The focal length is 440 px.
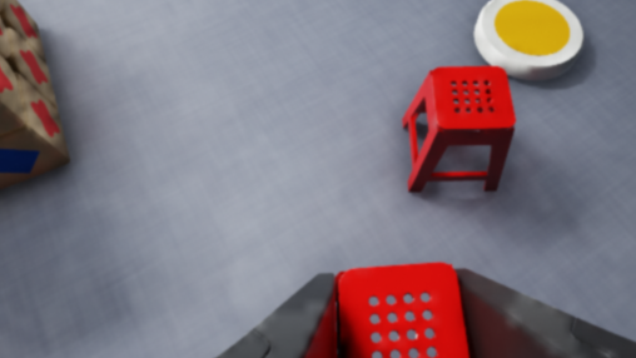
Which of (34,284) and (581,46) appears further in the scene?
(581,46)

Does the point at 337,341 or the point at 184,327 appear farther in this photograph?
the point at 184,327

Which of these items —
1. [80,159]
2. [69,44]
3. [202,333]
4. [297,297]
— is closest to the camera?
[297,297]

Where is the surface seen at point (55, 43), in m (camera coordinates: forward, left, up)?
(0.220, 0.126, 0.066)

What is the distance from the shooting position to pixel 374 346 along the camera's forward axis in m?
0.09

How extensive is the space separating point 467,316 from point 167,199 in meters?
0.13

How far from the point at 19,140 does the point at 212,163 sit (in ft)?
0.22

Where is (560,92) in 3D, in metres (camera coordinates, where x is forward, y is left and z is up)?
(0.193, -0.110, 0.039)

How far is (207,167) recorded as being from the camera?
0.19m

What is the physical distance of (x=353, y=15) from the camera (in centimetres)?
21.9

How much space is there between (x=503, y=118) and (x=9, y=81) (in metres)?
0.17

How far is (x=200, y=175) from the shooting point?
184mm

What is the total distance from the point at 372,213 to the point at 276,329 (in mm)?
105

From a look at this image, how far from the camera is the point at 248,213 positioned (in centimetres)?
17.6

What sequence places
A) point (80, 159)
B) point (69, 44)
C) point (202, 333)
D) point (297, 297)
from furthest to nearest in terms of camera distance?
point (69, 44)
point (80, 159)
point (202, 333)
point (297, 297)

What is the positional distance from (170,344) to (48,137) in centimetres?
9.3

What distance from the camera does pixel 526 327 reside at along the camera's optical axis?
0.07 metres

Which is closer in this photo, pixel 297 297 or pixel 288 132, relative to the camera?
pixel 297 297

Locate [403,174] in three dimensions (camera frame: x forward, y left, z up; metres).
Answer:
(0.179, -0.035, 0.002)

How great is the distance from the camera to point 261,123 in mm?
194

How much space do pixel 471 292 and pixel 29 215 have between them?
0.17 meters

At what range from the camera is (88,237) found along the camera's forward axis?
175 mm

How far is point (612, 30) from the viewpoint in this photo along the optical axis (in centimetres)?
20.7
